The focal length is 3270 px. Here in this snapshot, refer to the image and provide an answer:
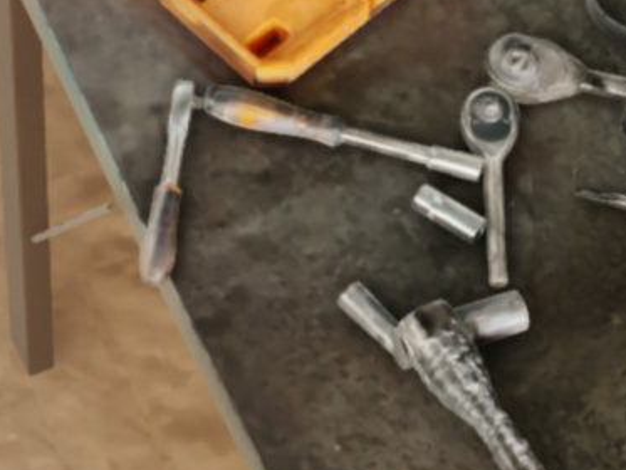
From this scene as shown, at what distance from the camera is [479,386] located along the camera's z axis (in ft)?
7.086

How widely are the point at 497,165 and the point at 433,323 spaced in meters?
0.158

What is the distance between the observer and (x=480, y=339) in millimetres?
2206

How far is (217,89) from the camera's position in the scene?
7.516 feet

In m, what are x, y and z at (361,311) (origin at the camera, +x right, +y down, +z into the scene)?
(0.033, 0.052, 2.214)

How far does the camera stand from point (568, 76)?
2.314 meters

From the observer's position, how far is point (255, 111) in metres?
2.284

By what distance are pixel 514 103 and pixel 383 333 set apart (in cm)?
21.0

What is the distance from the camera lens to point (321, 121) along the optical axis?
228.5cm

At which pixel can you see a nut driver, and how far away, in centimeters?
(336, 130), 228.2 centimeters

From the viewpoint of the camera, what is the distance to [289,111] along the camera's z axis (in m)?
2.286

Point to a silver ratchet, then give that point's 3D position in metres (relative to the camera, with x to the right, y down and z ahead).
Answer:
(534, 59), at (0.157, -0.124, 2.320)

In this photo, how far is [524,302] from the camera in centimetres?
221.2

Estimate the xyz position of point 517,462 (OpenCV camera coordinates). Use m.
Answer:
(0.134, 0.148, 2.133)
